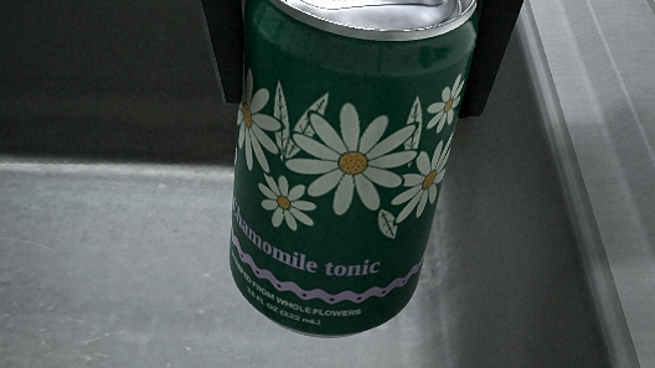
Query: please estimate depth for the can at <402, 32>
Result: roughly 0.209 m
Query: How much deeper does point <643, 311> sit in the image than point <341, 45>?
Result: roughly 0.034 m
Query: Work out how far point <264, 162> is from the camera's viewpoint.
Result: roughly 0.240 m
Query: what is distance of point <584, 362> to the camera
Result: roughly 0.250 m
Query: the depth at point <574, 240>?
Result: roughly 0.272 m
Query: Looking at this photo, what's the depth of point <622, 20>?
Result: roughly 0.362 m
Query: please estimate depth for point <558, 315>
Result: roughly 0.278 m
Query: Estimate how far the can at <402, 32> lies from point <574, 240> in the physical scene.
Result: roughly 0.097 m
